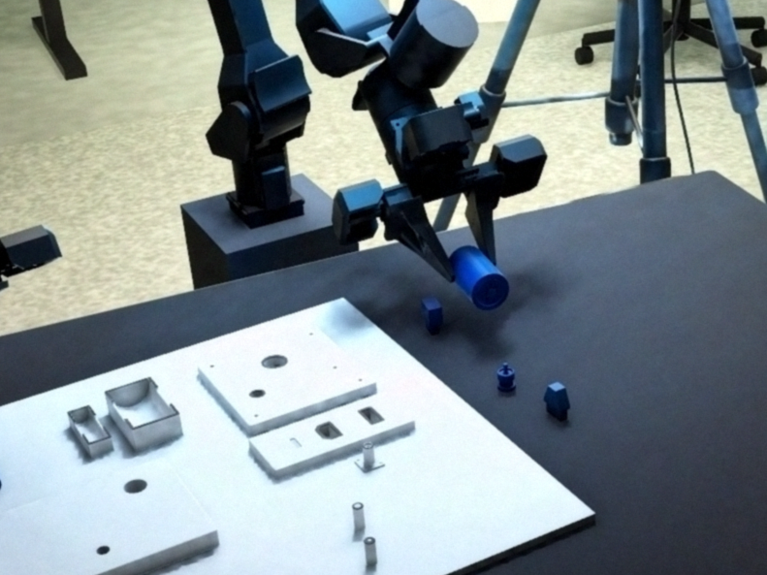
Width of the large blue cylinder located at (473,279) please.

1.3 in

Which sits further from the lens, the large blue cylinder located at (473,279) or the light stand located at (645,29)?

the light stand

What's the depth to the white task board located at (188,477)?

41.1 in

